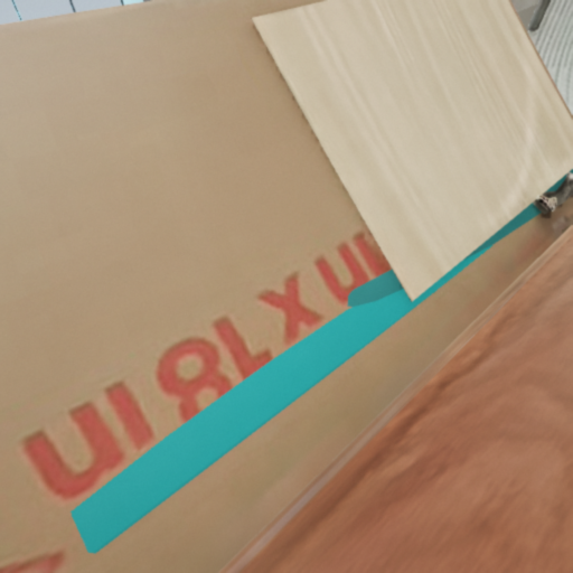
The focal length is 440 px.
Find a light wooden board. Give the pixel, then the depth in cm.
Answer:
(400, 103), 23.8 cm

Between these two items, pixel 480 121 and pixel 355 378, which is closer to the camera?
pixel 355 378

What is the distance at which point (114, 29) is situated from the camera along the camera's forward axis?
0.171 m

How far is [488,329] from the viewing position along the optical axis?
6.10 inches

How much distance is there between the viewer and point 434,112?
0.819 feet

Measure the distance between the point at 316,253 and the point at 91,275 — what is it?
0.092m

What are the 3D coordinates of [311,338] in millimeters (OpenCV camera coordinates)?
(10, 22, 185)

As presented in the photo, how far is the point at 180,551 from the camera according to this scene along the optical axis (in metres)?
0.145

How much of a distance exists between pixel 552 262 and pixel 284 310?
0.112m

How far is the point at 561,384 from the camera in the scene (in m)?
0.128

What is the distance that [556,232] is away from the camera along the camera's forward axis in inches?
11.07

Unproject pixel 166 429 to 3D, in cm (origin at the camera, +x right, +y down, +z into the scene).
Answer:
(-4.1, 4.9, 15.1)

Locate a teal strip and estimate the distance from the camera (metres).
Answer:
[177,449], 0.151 metres

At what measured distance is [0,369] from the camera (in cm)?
13.3

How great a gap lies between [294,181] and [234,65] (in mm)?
57

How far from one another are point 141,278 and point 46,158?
2.01 inches

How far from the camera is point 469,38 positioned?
28.0cm

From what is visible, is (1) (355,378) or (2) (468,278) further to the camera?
(2) (468,278)

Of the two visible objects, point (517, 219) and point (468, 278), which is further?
point (517, 219)
